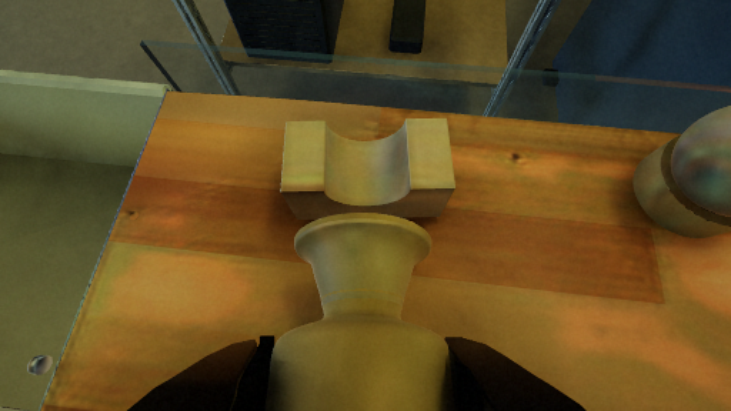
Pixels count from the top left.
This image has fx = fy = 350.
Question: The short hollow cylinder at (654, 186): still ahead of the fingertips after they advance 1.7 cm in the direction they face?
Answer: yes

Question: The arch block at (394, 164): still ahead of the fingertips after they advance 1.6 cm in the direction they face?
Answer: yes

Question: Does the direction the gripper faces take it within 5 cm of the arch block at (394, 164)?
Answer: no

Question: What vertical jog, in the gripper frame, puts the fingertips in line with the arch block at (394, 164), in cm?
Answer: up 7 cm

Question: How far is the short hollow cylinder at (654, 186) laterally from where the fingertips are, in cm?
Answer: right 12 cm

